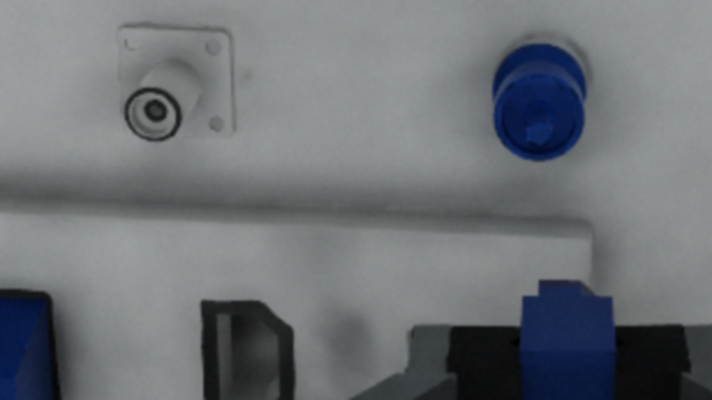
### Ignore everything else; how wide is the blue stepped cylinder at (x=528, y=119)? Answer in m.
0.014 m

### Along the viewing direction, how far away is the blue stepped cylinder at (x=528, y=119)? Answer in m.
Estimated at 0.237 m.

